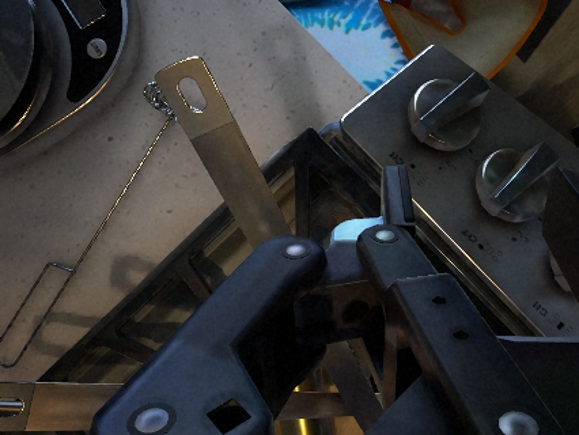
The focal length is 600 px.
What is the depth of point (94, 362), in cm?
43.8
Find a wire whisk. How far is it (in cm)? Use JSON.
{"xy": [152, 147], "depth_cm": 43.8}
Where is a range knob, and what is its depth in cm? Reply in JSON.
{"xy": [443, 109], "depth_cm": 39.3}
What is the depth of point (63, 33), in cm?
44.0
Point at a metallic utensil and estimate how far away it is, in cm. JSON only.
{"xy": [222, 146], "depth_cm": 24.3}
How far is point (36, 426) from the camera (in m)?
0.244
